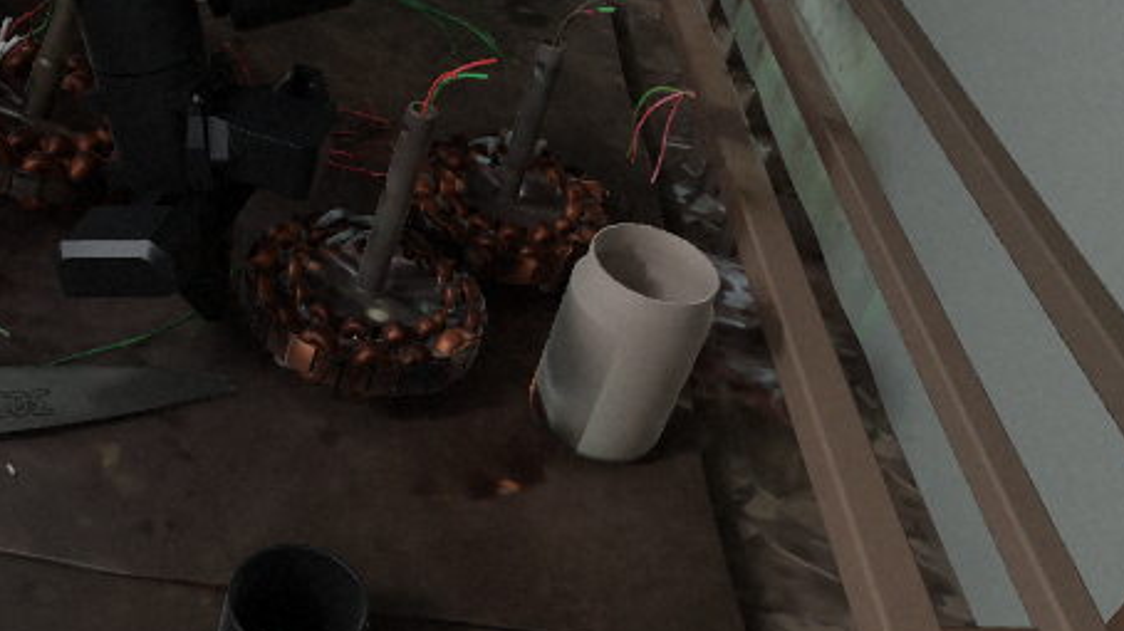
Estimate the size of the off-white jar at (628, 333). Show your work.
Physical span ≈ 12.7 cm
Endpoints: (584, 455), (666, 232)
Apparent span = √((666 − 584)² + (455 − 232)²) = 238 px
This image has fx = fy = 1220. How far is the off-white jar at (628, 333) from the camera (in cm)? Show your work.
Depth = focal length × physical span ÷ apparent span = 1220 × 12.7 ÷ 238 = 65.1 cm
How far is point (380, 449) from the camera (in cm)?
63.4
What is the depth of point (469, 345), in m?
0.656
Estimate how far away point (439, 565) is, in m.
0.581
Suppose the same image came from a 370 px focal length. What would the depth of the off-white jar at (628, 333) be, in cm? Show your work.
Depth = focal length × physical span ÷ apparent span = 370 × 12.7 ÷ 238 = 19.7 cm
